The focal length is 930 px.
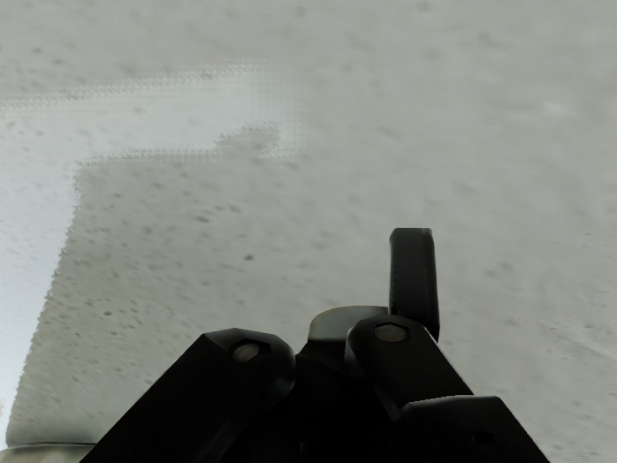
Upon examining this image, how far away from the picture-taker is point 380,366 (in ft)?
0.38

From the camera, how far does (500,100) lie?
0.903ft

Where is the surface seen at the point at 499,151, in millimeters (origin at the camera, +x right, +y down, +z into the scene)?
(60, -25, 290)

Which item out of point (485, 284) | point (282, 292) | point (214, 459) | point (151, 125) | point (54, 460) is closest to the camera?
point (214, 459)

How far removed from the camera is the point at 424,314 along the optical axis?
0.442 ft

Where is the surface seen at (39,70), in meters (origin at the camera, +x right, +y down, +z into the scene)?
(-0.088, -0.053, 0.308)

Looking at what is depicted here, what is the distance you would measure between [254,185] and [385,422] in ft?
0.73

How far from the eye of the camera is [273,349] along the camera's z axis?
119mm

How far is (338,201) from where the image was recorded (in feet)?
1.06

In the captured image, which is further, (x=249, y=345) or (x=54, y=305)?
(x=54, y=305)

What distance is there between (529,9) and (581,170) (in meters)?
0.06

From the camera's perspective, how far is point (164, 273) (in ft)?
1.23

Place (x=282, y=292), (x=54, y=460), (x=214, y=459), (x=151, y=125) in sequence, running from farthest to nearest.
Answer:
1. (x=54, y=460)
2. (x=282, y=292)
3. (x=151, y=125)
4. (x=214, y=459)

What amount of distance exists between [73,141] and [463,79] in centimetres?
14.0

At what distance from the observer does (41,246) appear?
378mm

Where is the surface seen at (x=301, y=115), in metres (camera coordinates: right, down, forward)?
(-0.002, -0.037, 0.297)

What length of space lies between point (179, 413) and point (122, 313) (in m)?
0.30

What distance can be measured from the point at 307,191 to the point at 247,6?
0.07 meters

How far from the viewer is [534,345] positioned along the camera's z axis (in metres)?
0.36

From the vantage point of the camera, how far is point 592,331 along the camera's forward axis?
0.34 metres

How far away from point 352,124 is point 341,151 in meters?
0.01

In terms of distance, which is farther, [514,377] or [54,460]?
[54,460]

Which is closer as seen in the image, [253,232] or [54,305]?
[253,232]
